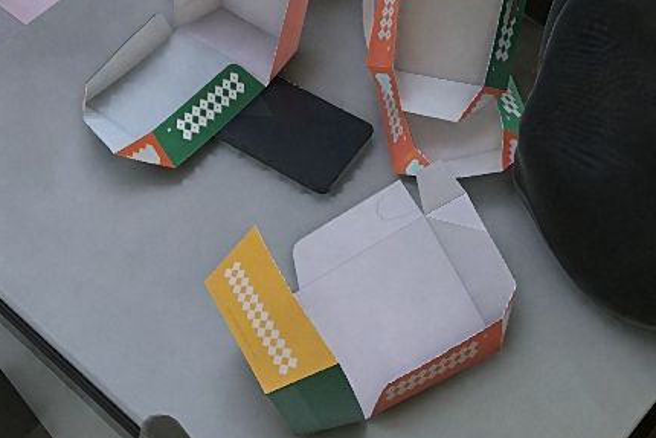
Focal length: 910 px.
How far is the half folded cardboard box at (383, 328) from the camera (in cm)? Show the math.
Physical size ≈ 14.1 cm
Opposite edges: (329, 222), (416, 392)
Apparent size = √((416 − 329)² + (392 − 222)²) = 191 px
Distance = focal length × physical size / apparent size = 910 × 14.1 / 191 = 67.2 cm
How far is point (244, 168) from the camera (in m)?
0.713
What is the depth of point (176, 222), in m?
0.693
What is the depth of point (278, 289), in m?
0.538
